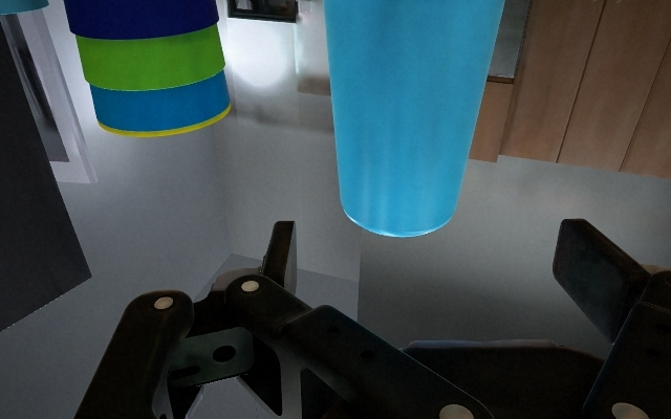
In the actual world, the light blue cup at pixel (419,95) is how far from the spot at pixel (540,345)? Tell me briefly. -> Estimated: 10 centimeters.
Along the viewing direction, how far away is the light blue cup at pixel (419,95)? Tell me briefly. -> Close to 17 centimeters.
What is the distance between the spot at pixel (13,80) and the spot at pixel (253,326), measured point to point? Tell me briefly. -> Looks like 99 centimeters.
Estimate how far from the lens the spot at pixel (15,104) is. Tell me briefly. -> 88 centimeters.
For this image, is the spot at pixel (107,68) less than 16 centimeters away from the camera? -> No.
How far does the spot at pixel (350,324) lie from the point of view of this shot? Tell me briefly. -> Roughly 9 centimeters from the viewpoint.
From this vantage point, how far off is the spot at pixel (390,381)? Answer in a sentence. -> The depth is 7 centimeters.
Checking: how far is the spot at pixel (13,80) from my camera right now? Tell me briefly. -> About 86 centimeters.
